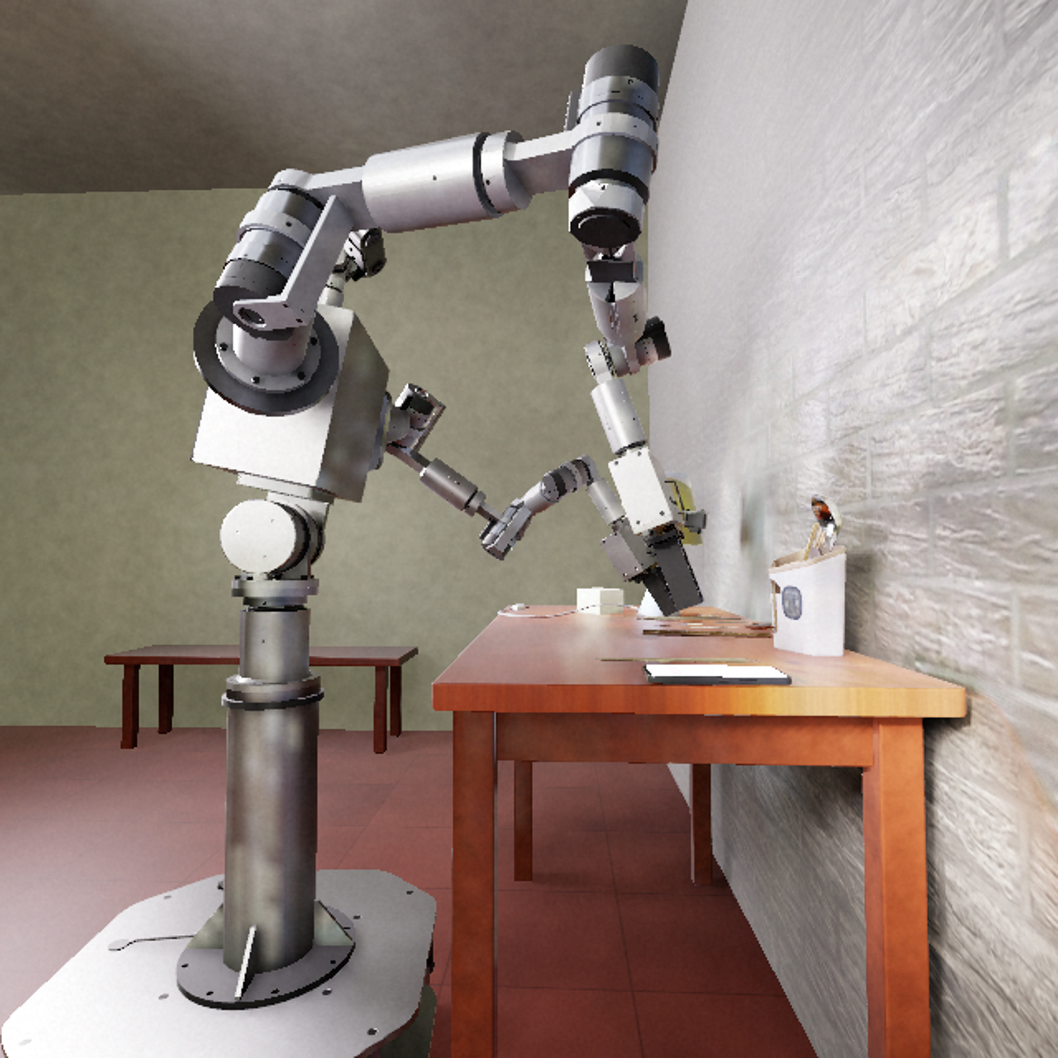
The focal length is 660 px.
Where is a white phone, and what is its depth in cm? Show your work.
Position in the image: (762, 673)
Edges: (643, 674), (791, 676)
Apparent size = sqrt((791 - 643)^2 + (676 - 674)^2) = 148 px
Actual size: about 16.3 cm
Depth = focal length * actual size / apparent size = 660 * 16.3 / 148 = 72.7 cm
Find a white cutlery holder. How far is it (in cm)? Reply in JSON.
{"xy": [800, 620], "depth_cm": 96.6}
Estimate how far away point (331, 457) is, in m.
0.923
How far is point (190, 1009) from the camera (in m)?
0.865
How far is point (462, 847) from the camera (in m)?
0.771
